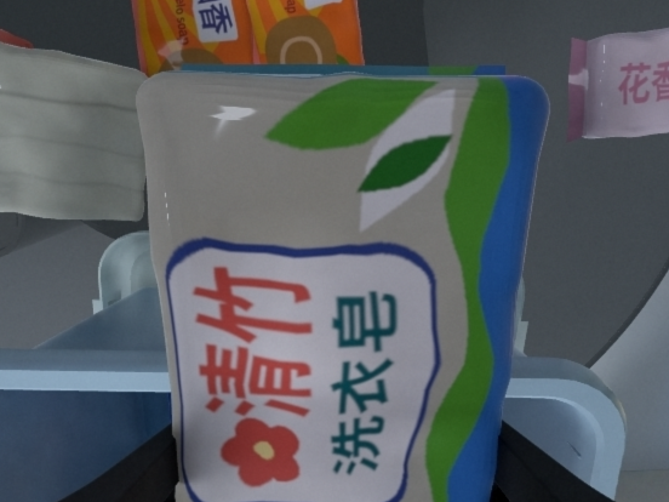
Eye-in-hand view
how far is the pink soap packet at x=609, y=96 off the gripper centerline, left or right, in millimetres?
From here, 162 millimetres right.
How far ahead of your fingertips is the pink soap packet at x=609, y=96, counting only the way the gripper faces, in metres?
Around 0.225 metres forward.
